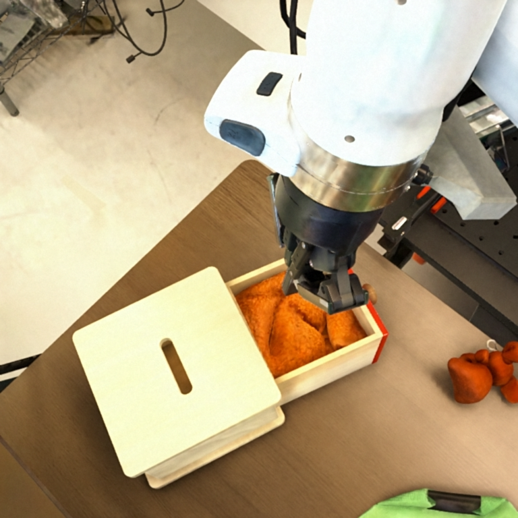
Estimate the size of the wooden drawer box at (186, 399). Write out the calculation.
True size ≈ 18.0 cm
Opposite edges: (138, 300), (215, 459)
Size in the image = √((215 - 138)² + (459 - 300)²) = 177 px
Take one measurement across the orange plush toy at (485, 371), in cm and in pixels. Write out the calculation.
True size ≈ 6.5 cm
Opposite edges: (449, 372), (513, 371)
Size in the image = √((513 - 449)² + (372 - 371)²) = 64 px
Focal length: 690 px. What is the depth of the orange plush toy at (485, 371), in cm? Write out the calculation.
Depth = focal length · true size / size in the image = 690 · 6.5 / 64 = 70.1 cm
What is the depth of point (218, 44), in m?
1.836
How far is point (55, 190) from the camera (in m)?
1.689
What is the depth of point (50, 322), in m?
1.545
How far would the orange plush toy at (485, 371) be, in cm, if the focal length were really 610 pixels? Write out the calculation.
Depth = focal length · true size / size in the image = 610 · 6.5 / 64 = 62.0 cm
